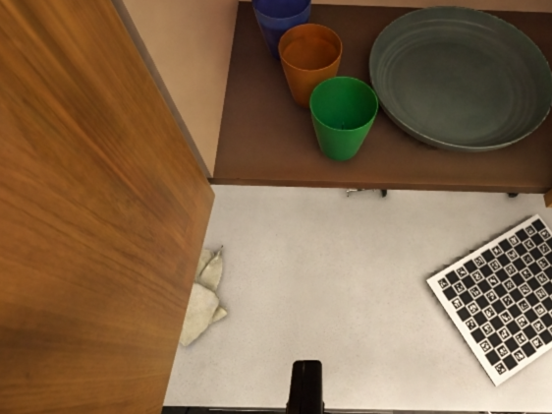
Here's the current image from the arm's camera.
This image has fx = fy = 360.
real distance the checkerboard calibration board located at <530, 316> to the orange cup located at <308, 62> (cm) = 81.4
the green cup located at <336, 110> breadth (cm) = 7.4
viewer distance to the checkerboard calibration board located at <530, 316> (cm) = 90.4
